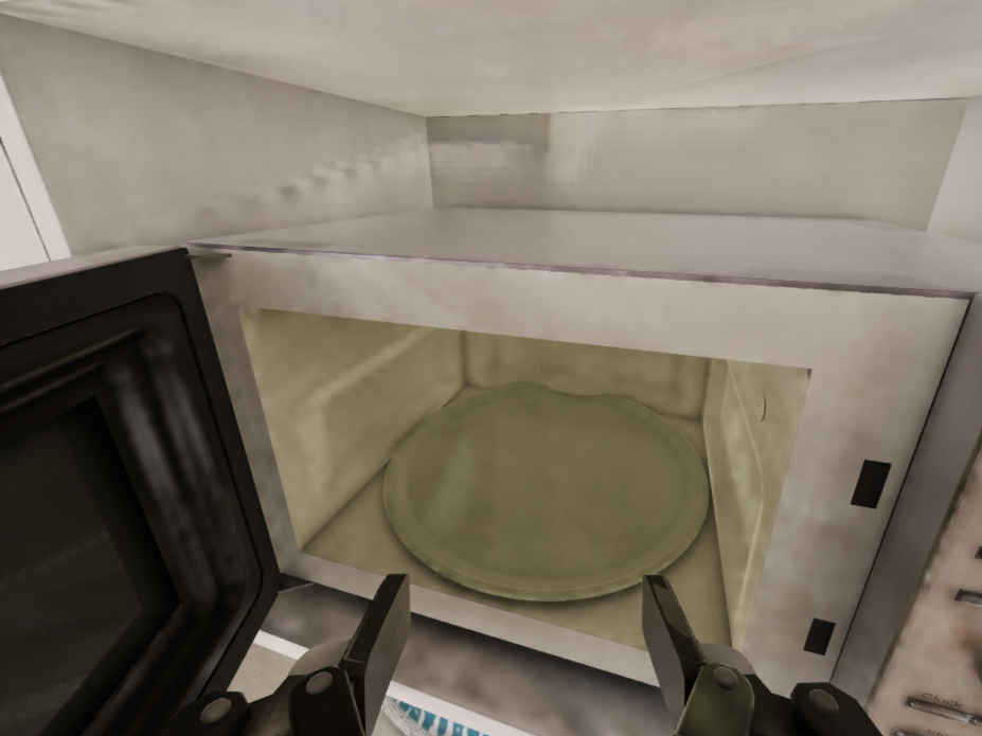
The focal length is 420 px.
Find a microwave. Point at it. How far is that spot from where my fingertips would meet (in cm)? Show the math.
Where the fingertips would meet: pixel (530, 579), depth ≈ 15.1 cm
Microwave: pixel (573, 497), depth ≈ 36.9 cm
Forward = object depth - fingertip depth = 36.9 - 15.1 = 21.8 cm
Right of the fingertips ≈ 3.1 cm
Down from the fingertips ≈ 5.2 cm
Total distance = √(forward² + right² + down²) = √(21.8² + 3.1² + 5.2²) = 22.6 cm
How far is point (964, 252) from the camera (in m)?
0.237
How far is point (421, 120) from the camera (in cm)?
51.1
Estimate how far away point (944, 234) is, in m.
0.385
